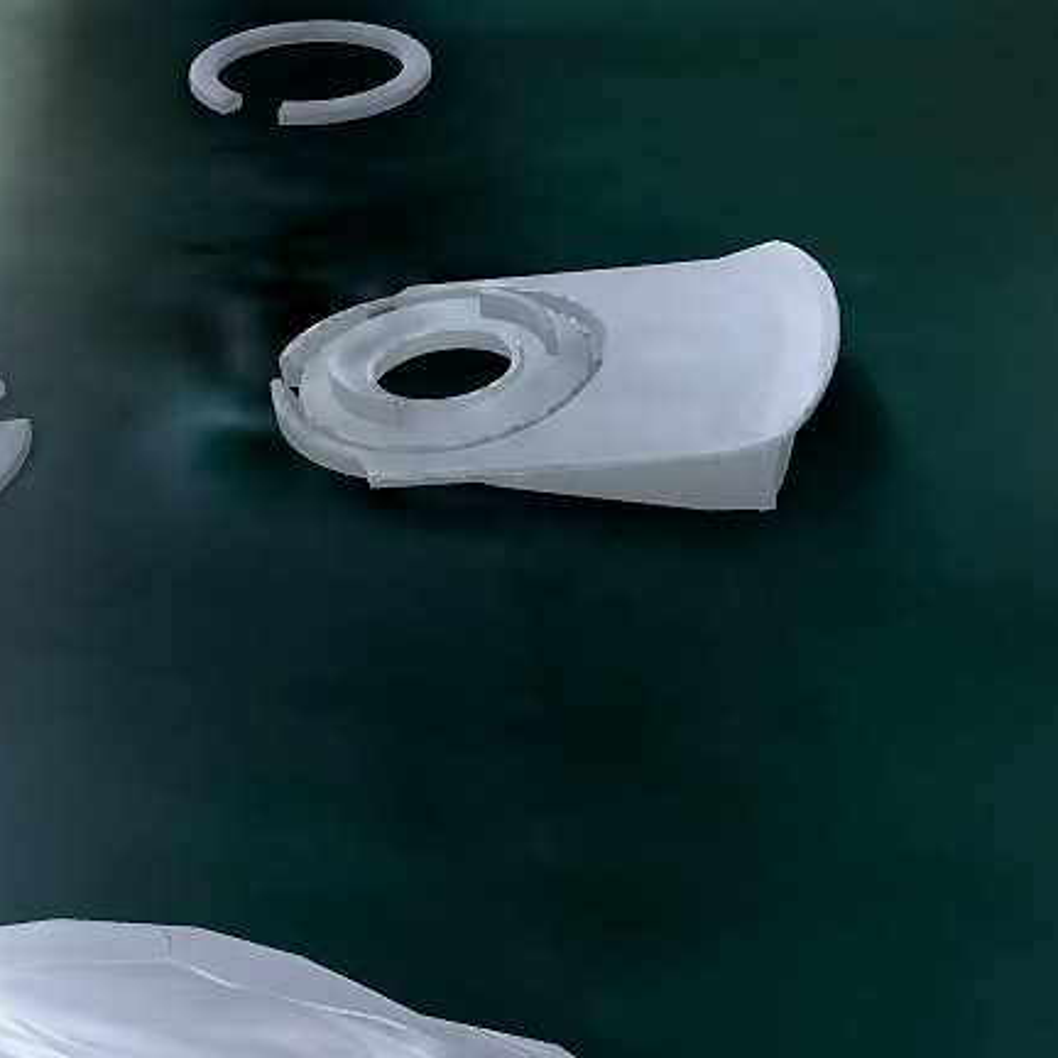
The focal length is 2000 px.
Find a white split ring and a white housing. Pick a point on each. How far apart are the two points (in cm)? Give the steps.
White split ring: at (385, 40), depth ≈ 43.8 cm
White housing: at (674, 351), depth ≈ 29.9 cm
Gap across the image ≈ 9.0 cm
Depth gap = 43.8 − 29.9 = 13.9 cm
Straight-line distance = √(gap across the image² + depth gap²) = √(9.0² + 13.9²) = 16.6 cm
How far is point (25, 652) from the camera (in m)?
0.269
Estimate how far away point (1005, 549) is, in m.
0.277
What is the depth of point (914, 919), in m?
0.221
